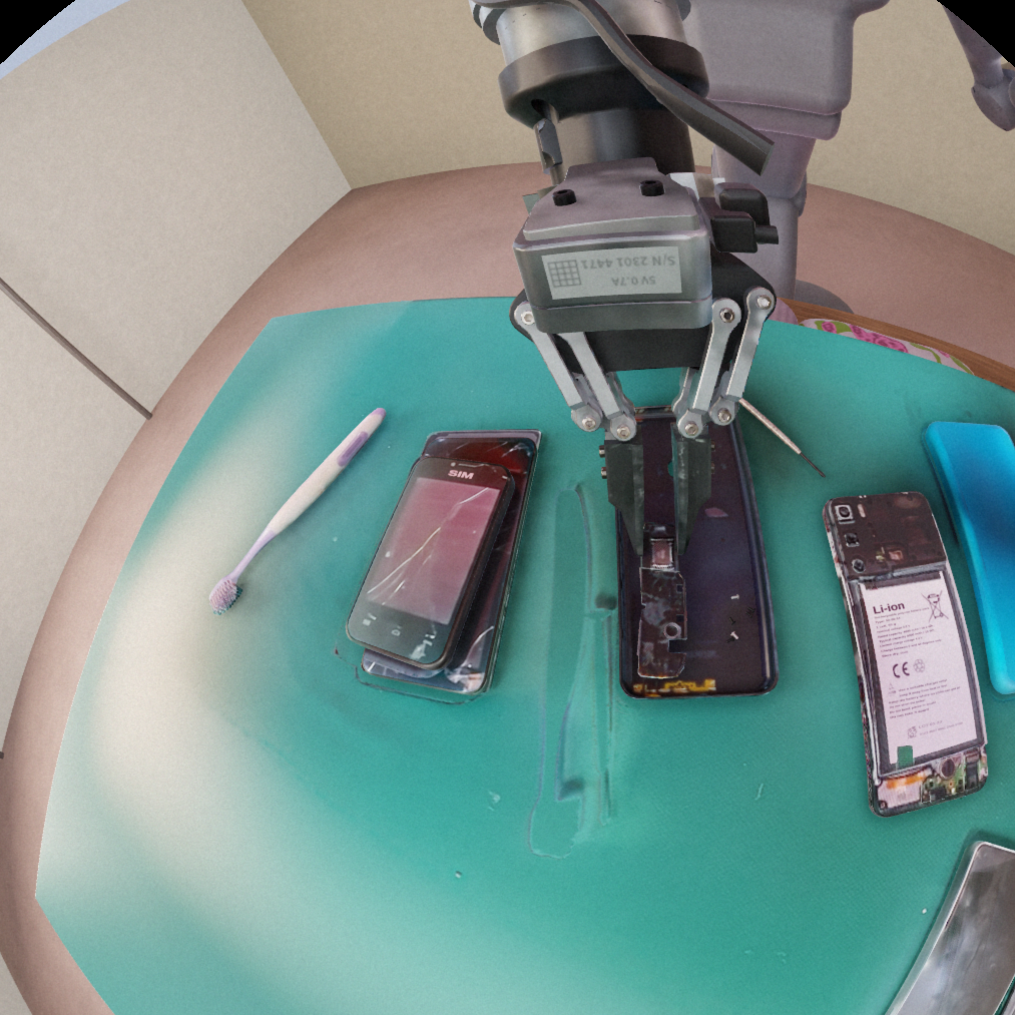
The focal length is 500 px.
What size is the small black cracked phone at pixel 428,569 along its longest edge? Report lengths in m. roughly 0.116m
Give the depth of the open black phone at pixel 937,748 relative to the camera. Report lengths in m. roughly 0.163m
